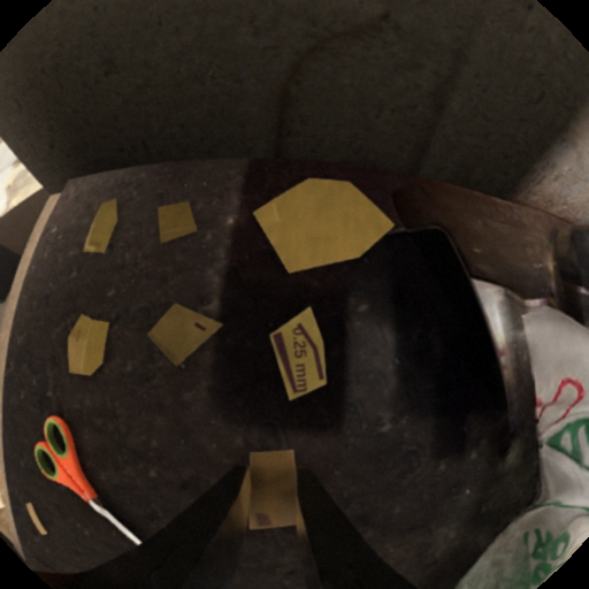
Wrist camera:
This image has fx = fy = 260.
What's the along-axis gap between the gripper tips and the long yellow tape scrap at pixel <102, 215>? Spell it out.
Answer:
nine centimetres
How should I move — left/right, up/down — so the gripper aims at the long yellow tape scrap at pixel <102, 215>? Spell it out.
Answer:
left: thirteen centimetres, up: eleven centimetres
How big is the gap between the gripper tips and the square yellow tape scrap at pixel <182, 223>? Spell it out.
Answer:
fourteen centimetres
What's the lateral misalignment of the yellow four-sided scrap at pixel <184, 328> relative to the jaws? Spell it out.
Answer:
left: five centimetres
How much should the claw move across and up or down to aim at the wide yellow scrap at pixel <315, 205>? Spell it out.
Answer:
right: two centimetres, up: ten centimetres
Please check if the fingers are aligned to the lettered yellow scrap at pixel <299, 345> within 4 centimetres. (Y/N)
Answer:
Y
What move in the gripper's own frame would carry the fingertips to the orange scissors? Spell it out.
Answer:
left: twelve centimetres, down: five centimetres, forward: one centimetre
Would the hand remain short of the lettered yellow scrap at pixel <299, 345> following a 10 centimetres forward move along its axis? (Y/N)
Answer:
N
